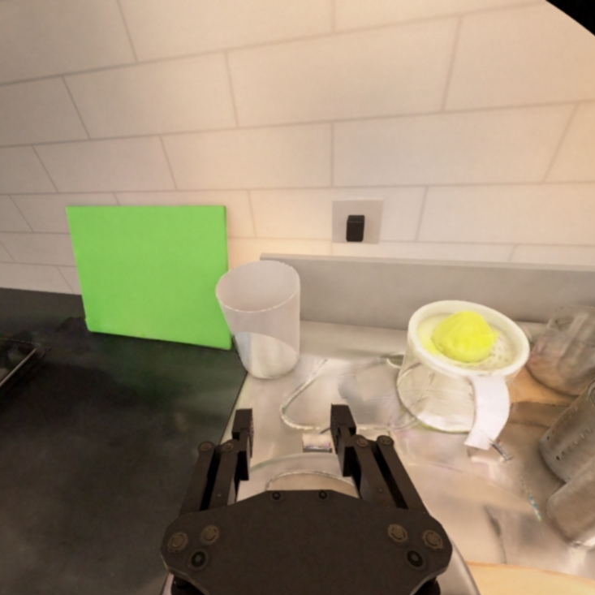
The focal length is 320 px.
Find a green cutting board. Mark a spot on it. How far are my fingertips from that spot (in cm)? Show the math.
Where the fingertips would meet: at (291, 417), depth ≈ 17.1 cm
Green cutting board: at (139, 263), depth ≈ 71.3 cm
Forward = object depth − fingertip depth = 71.3 − 17.1 = 54.2 cm
Right of the fingertips ≈ -29.4 cm
Down from the fingertips ≈ -16.2 cm
Distance = √(forward² + right² + down²) = √(54.2² + (-29.4)² + (-16.2)²) = 63.8 cm
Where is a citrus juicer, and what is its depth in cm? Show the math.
Location: (440, 326)
Opposite edges: (444, 301), (508, 414)
Size in pixels = √((508 − 444)² + (414 − 301)²) = 130 px
Real size ≈ 19.5 cm
Depth = focal length × real size / size in pixels = 320 × 19.5 / 130 = 48.0 cm
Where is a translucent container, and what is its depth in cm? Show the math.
Location: (253, 306)
Opposite edges: (258, 260), (258, 376)
Size in pixels = 376 − 260 = 116 px
Real size ≈ 22.5 cm
Depth = focal length × real size / size in pixels = 320 × 22.5 / 116 = 62.1 cm
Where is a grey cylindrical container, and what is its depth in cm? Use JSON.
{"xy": [593, 340], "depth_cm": 48.7}
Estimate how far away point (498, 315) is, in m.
0.494
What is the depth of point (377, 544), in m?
0.099
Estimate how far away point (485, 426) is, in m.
0.406
